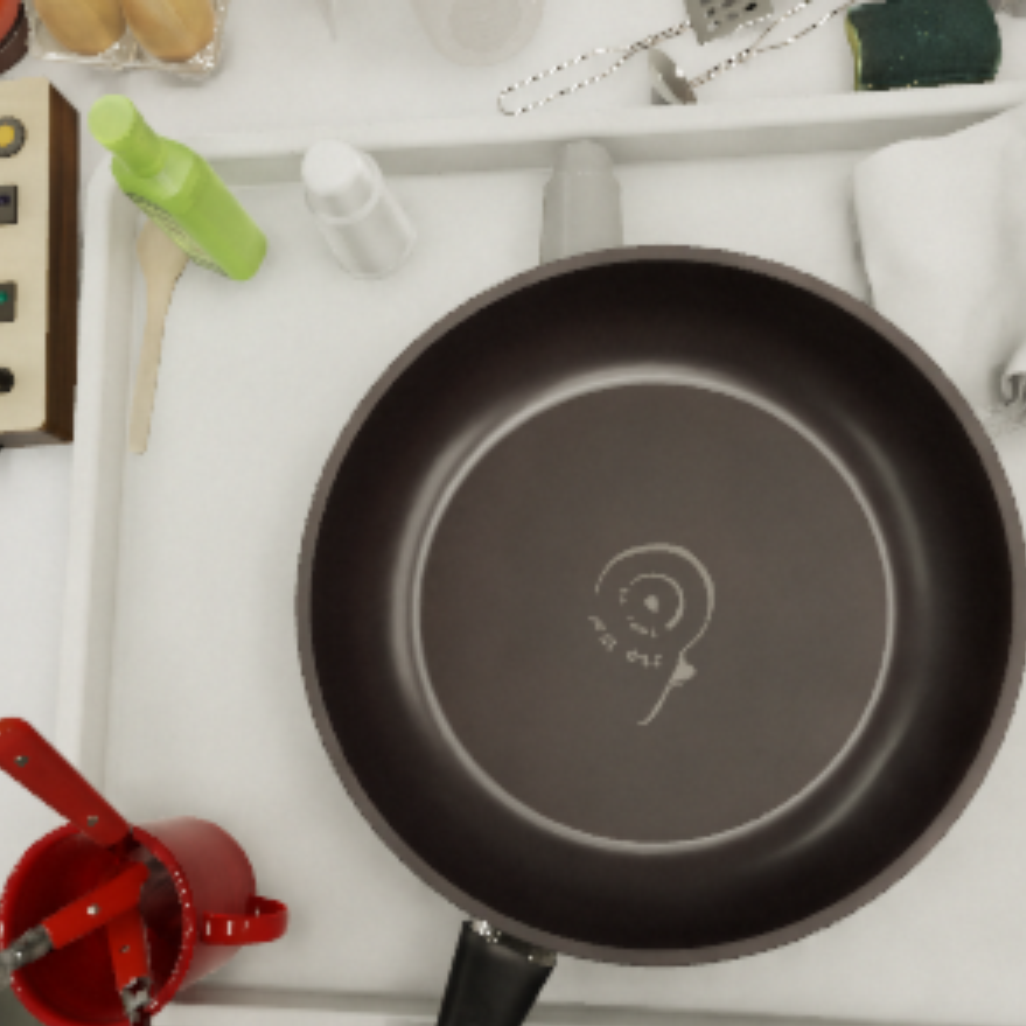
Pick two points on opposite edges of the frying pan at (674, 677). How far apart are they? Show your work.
Real span ~ 28.7 cm
Edge pixels: (335, 770), (1014, 706)
Span in pixels = sqrt((1014 - 335)**2 + (770 - 706)**2) = 682 px
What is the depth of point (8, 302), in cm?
51.5
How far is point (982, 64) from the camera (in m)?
0.47
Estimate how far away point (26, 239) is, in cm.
52.1
